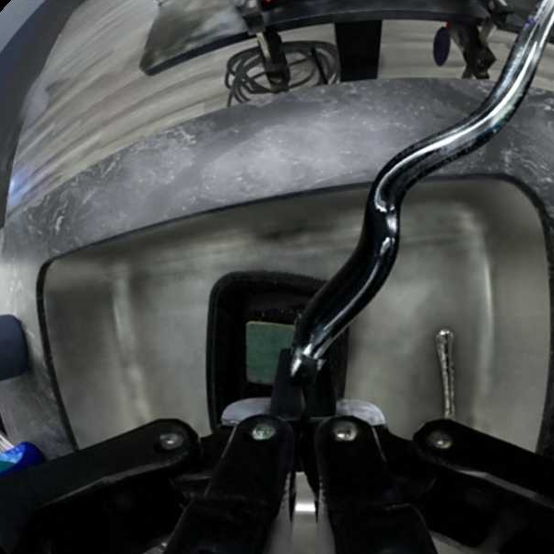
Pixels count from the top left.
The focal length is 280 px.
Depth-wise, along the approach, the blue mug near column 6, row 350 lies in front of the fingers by 8.8 cm.
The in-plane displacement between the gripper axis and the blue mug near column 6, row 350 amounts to 37.9 cm to the left and 7.8 cm down.
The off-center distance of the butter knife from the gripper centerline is 15.8 cm to the right.
